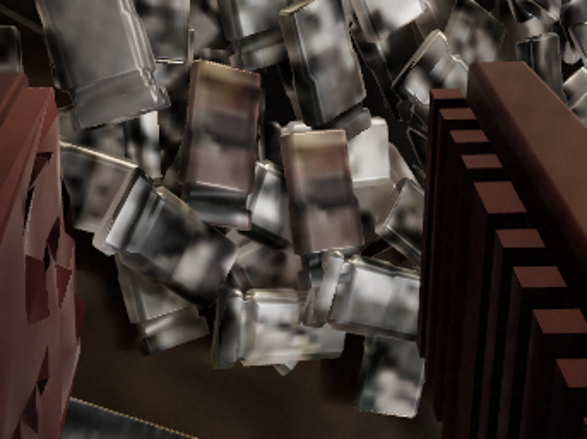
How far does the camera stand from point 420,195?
13.3 centimetres

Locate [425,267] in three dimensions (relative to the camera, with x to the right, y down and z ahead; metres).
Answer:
(0.009, 0.003, 0.079)

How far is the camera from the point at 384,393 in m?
0.134

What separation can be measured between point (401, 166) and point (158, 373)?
0.134 ft

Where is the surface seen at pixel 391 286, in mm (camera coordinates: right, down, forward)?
(11, 7, 125)

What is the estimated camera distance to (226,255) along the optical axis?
11.8 centimetres

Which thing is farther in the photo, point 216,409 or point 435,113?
point 216,409

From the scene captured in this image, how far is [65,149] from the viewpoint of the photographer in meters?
0.109

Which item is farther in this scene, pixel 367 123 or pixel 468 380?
pixel 367 123

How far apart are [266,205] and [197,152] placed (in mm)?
10

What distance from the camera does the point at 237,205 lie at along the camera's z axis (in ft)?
0.386

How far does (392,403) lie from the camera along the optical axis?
0.134 meters

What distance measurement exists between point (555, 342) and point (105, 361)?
3.27 inches

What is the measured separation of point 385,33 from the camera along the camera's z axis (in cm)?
12.9

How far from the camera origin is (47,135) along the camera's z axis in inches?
2.80

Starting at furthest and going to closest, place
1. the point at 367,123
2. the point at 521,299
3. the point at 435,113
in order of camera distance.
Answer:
1. the point at 367,123
2. the point at 435,113
3. the point at 521,299

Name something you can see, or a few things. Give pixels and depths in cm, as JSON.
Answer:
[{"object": "small metallic block", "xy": [332, 204], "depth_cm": 12.1}]
